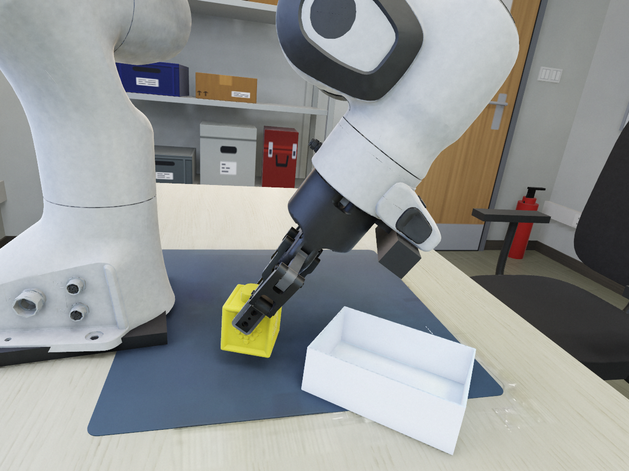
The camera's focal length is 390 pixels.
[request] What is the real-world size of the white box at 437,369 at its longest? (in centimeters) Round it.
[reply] 16 cm
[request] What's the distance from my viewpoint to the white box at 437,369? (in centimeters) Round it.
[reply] 42 cm
